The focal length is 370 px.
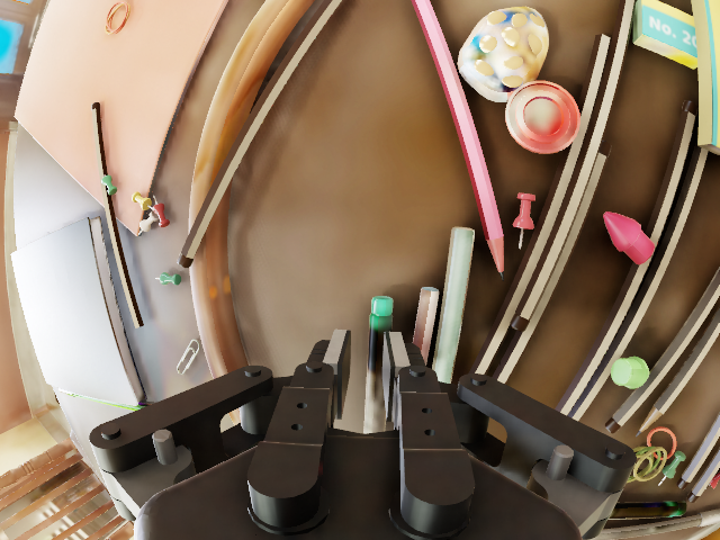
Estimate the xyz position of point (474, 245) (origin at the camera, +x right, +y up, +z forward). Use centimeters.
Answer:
(4.8, 1.0, 15.1)

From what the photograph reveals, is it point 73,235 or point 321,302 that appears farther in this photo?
point 73,235

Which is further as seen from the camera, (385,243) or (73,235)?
(73,235)

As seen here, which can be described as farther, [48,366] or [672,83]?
[48,366]

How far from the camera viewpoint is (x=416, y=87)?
0.145 metres

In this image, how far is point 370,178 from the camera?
15.9 cm

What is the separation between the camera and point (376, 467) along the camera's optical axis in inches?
2.73

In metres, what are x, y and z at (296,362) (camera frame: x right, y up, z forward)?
(-0.033, -0.048, 0.187)

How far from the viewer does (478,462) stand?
0.070m

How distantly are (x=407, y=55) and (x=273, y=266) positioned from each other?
0.117 m

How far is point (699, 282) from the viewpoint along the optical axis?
0.121m

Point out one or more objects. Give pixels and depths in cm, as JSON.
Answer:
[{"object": "notebook", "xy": [86, 344], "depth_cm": 25.8}, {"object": "striped pencil", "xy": [221, 181], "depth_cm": 15.5}, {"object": "pink pointed cap", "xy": [628, 228], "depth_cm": 11.8}]

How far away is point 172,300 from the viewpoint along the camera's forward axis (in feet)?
0.759

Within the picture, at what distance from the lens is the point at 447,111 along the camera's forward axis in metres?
0.144

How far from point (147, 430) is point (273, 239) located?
11.8 centimetres

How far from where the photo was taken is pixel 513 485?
2.43 inches

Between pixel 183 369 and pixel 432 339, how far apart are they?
0.593 feet

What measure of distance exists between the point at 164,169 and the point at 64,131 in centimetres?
14.5
